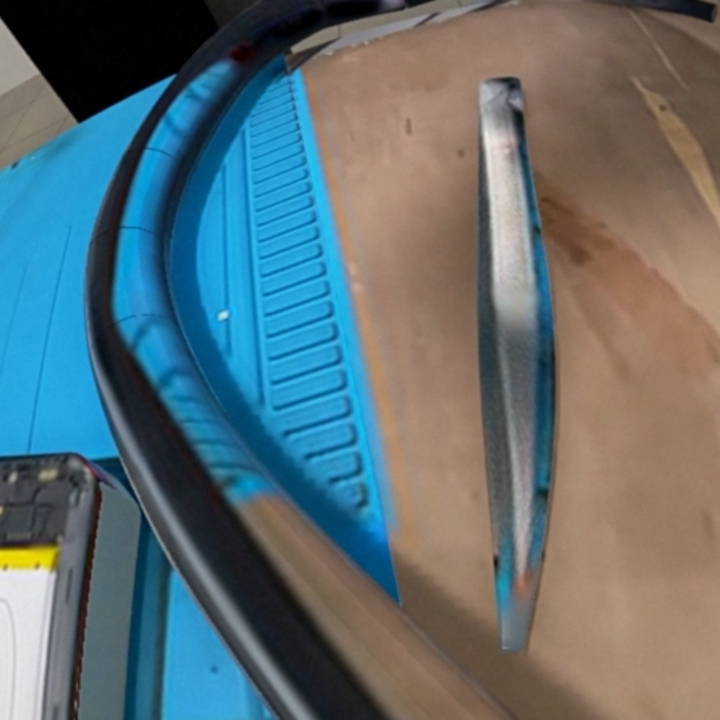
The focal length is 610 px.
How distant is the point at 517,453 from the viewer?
10.1cm

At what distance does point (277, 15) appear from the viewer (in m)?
0.20

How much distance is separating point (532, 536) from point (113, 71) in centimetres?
44.4

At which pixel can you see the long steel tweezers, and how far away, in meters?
(516,478), 0.099 meters

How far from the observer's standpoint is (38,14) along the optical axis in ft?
1.13

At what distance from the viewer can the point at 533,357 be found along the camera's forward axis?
0.358ft

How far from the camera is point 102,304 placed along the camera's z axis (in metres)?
0.13

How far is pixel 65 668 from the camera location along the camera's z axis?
9.2cm

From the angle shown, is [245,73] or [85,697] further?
[245,73]

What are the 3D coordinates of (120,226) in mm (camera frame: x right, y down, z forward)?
(-61, -34, 143)

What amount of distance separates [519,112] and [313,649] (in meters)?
0.14

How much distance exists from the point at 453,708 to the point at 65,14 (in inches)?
18.25

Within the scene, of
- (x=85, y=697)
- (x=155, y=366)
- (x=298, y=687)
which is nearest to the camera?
(x=298, y=687)

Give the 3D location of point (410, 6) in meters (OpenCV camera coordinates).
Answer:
(0.021, -0.142, 0.214)

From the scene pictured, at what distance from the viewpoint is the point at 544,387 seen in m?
0.11

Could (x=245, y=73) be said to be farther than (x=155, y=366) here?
Yes

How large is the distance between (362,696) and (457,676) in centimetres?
1.2

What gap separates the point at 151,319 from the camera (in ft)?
0.41
